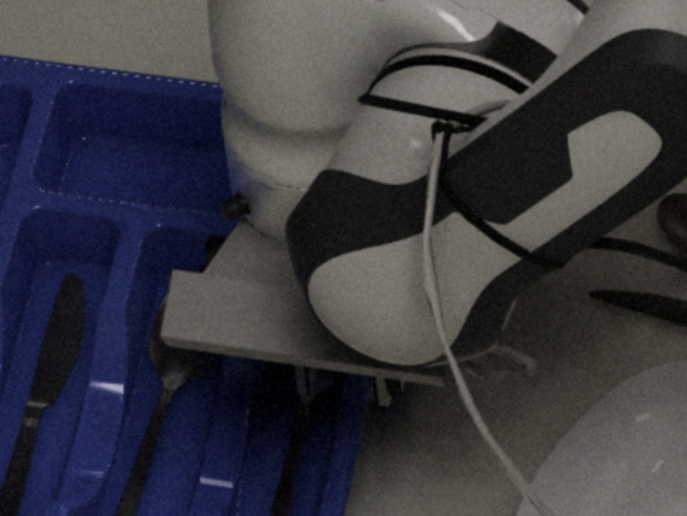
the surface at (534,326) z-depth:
1.78 meters.
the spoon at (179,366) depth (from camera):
1.77 meters.
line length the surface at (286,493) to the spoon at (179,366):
0.10 meters.
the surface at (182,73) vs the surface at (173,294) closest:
The surface at (173,294).
